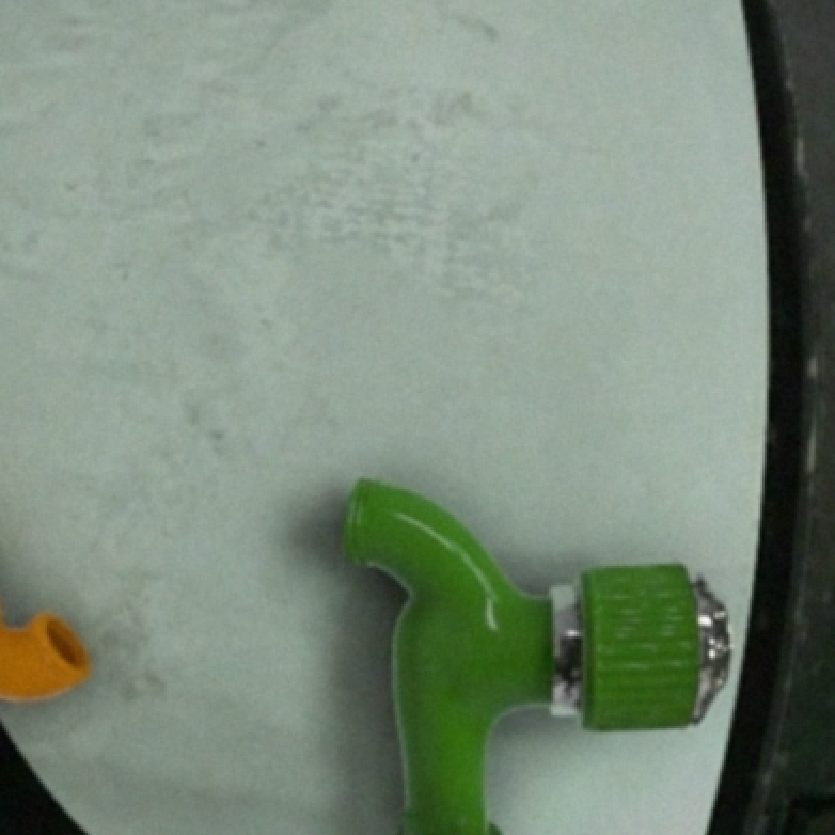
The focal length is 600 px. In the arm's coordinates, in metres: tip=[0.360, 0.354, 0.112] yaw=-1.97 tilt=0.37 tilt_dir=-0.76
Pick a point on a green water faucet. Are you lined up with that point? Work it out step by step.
Green water faucet: at (462, 620)
Going straight down, the gripper lands at: (475, 790)
Error right in the picture: about -0.002 m
Error up in the picture: about 0.041 m
Picture right, in the arm's axes = (cos(yaw), sin(yaw)) = (cos(-1.97), sin(-1.97)) = (-0.389, -0.921)
Picture up, in the arm's axes = (-sin(yaw), cos(yaw)) = (0.921, -0.389)
Move = error right * picture right + error up * picture up = -0.002 * (-0.389, -0.921) + 0.041 * (0.921, -0.389) = (0.039, -0.014) m
Goal = tip + move = (0.360, 0.354) + (0.039, -0.014) = (0.399, 0.340) m
Length of the move = sqrt(0.039^2 + (-0.014)^2) = 0.041 m
Lined up (within 0.02 m)? 0.041 >= 0.02, so no
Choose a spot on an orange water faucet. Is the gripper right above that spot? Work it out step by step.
Orange water faucet: at (30, 663)
Going straight down, the gripper lands at: (475, 790)
Error right in the picture: about -0.108 m
Error up in the picture: about 0.022 m
Picture right, in the arm's axes = (cos(yaw), sin(yaw)) = (cos(-1.97), sin(-1.97)) = (-0.389, -0.921)
Picture up, in the arm's axes = (-sin(yaw), cos(yaw)) = (0.921, -0.389)
Move = error right * picture right + error up * picture up = -0.108 * (-0.389, -0.921) + 0.022 * (0.921, -0.389) = (0.062, 0.091) m
Goal = tip + move = (0.360, 0.354) + (0.062, 0.091) = (0.422, 0.445) m
Length of the move = sqrt(0.062^2 + 0.091^2) = 0.110 m
Lined up (within 0.02 m)? 0.110 >= 0.02, so no
